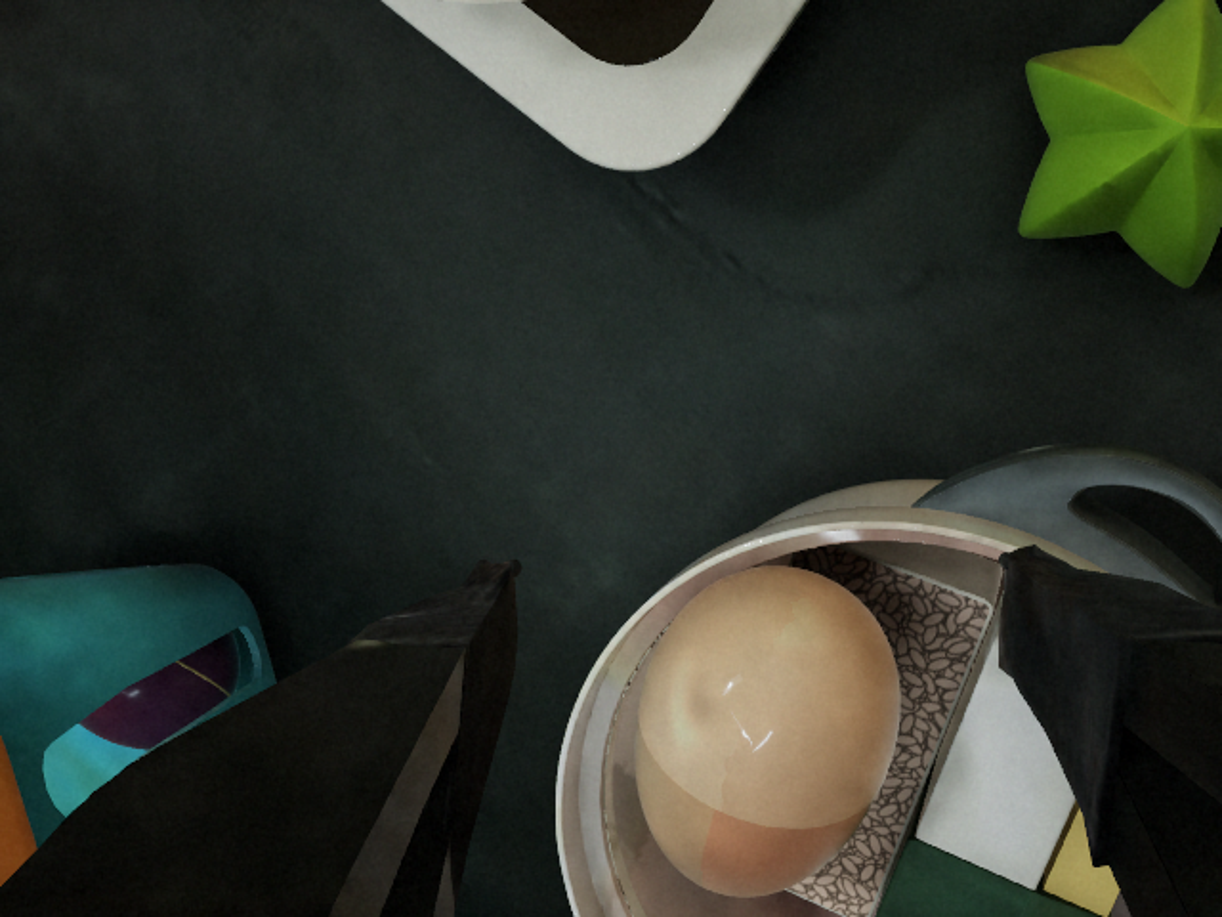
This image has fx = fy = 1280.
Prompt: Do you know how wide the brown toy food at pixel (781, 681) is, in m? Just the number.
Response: 0.040

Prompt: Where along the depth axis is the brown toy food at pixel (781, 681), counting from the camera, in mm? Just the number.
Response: 190

